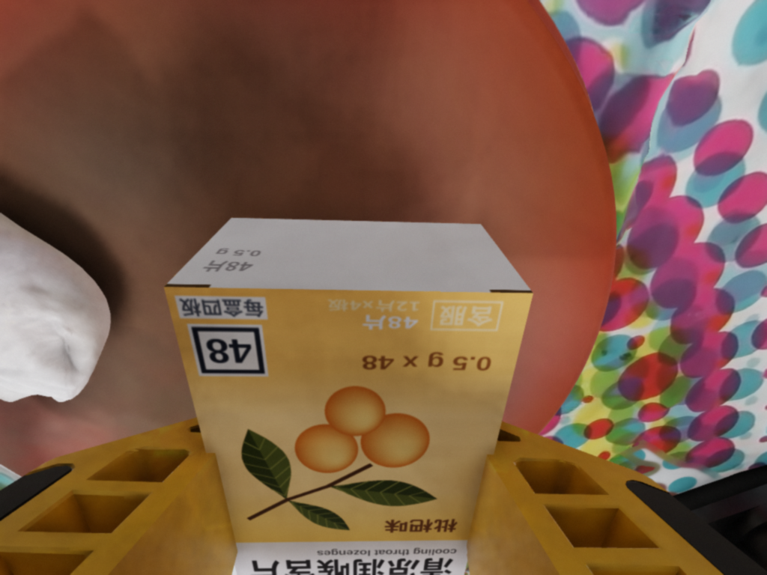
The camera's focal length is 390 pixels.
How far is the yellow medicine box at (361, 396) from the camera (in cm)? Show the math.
Actual size ≈ 5.1 cm
Endpoints: (191, 396), (507, 396)
Size in pixels = 507 − 191 = 316 px
Distance = focal length × actual size / size in pixels = 390 × 5.1 / 316 = 6.3 cm
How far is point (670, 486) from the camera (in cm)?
28.2
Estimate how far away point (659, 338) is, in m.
0.22
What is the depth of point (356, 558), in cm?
8.5
